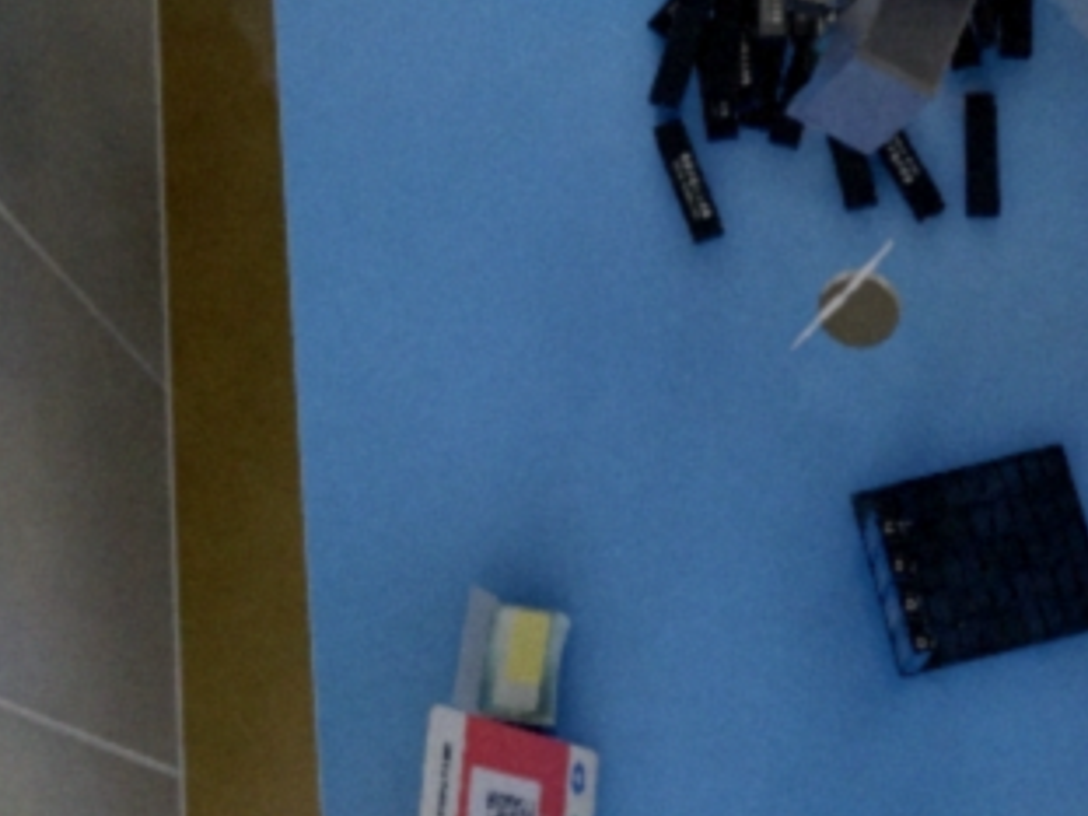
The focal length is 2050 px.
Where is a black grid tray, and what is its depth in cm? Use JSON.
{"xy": [1030, 562], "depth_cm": 115.3}
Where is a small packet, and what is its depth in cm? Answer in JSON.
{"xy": [498, 688], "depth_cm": 112.9}
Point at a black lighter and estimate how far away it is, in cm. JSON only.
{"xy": [690, 173], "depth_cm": 123.0}
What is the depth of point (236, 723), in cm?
206.2
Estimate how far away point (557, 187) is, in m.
1.244
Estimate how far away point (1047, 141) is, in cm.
124.0
